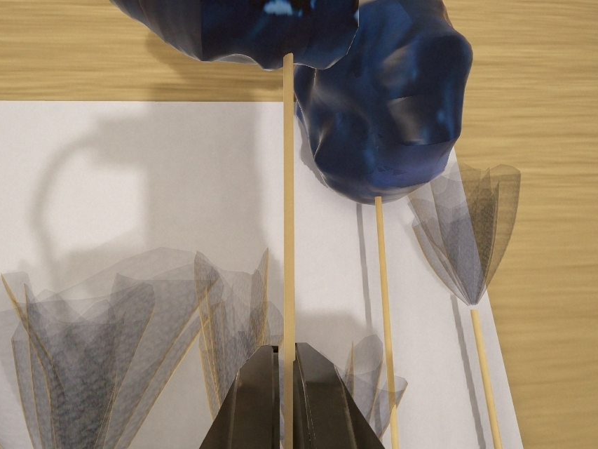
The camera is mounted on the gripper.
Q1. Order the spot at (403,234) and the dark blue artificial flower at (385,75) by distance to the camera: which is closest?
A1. The dark blue artificial flower at (385,75) is closer.

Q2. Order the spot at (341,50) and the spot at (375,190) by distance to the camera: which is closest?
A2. The spot at (341,50) is closer.

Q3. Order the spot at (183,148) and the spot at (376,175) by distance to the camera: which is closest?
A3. The spot at (376,175) is closer.

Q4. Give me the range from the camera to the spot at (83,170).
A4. It's about 0.176 meters away.

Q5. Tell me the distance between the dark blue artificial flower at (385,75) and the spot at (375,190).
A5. ~0.045 meters

